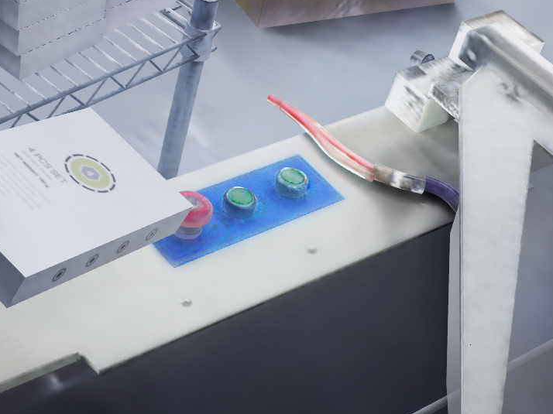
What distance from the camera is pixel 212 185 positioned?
1.072 m

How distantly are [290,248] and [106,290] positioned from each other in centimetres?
17.2

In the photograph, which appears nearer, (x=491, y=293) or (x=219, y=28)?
(x=491, y=293)

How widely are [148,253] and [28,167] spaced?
0.679 feet

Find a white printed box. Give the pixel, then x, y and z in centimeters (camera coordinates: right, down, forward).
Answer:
(44, 222), at (-15.1, 1.0, 76.9)

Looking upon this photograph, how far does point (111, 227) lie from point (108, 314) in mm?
145

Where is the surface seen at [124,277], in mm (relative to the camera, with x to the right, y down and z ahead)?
(-124, 57, 963)

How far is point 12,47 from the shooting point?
110.2 cm

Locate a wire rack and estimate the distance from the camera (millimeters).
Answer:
(196, 41), 1260 millimeters

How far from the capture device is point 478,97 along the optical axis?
114.1 centimetres

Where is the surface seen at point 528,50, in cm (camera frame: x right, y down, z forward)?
(24.4, -15.1, 118.1)

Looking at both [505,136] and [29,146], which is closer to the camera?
[29,146]

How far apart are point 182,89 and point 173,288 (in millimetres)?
393

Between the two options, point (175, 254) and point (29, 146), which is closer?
point (29, 146)

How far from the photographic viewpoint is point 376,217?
42.85 inches

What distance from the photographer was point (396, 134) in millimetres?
1190

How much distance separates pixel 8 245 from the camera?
73.2 centimetres

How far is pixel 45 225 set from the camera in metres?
0.767

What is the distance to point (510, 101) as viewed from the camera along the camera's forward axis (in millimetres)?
1147
